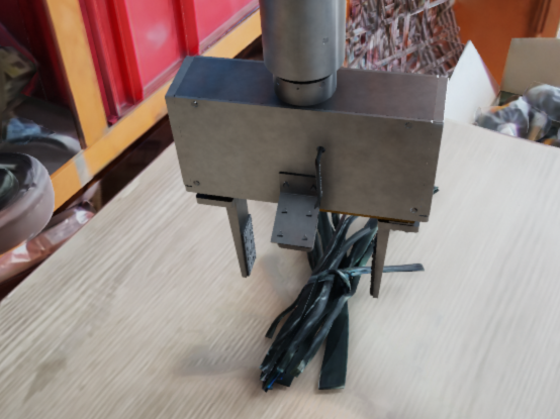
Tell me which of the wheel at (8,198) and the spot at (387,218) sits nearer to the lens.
The spot at (387,218)
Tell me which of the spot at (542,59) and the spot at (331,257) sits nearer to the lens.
The spot at (331,257)
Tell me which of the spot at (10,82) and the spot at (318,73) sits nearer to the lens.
The spot at (318,73)
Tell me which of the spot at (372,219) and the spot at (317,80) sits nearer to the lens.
The spot at (317,80)
